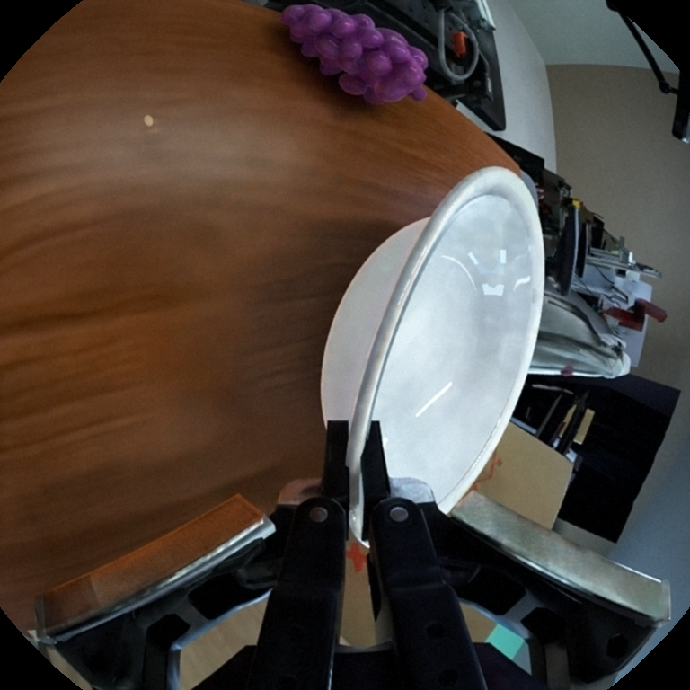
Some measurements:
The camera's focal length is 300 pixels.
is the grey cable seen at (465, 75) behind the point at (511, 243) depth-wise yes
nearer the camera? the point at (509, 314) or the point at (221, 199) the point at (221, 199)
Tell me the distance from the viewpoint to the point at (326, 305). 15.0 cm
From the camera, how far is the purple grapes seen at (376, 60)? 8.6 cm
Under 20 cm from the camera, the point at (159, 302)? yes
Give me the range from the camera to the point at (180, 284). 9.9 cm
